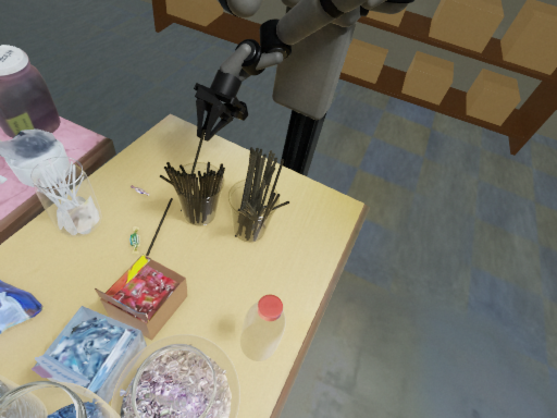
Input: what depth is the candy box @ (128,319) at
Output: Roughly 60.9 cm.
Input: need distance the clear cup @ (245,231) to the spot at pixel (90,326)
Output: Roughly 33.5 cm.
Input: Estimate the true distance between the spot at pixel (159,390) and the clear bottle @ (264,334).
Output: Roughly 18.8 cm.
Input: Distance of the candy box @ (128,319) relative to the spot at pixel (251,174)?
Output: Roughly 35.9 cm.
